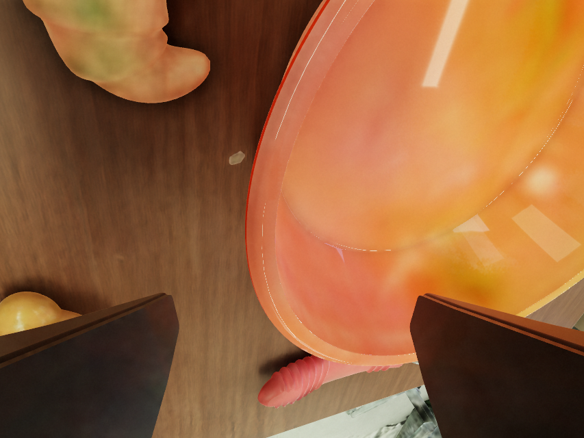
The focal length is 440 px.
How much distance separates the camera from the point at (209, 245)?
That's 5.8 inches.
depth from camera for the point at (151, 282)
About 5.8 inches.
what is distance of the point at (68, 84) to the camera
Roughly 4.0 inches.
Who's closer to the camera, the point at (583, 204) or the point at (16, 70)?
The point at (16, 70) is nearer the lens.
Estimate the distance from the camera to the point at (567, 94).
I'd estimate 6.6 inches.
